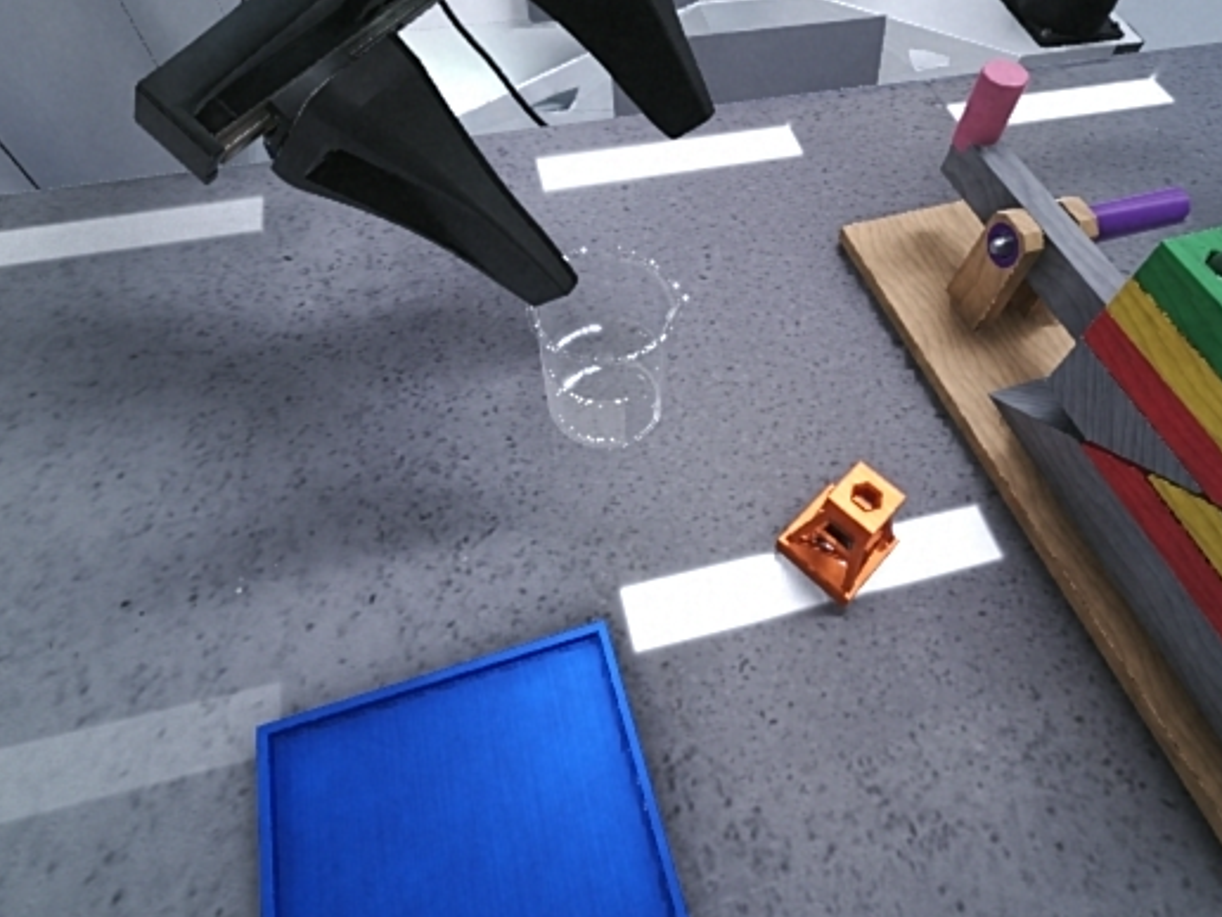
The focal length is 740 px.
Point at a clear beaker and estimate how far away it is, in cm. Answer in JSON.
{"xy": [600, 330], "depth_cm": 27.1}
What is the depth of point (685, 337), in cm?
30.4
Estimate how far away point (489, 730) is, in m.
0.216
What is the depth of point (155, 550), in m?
0.245
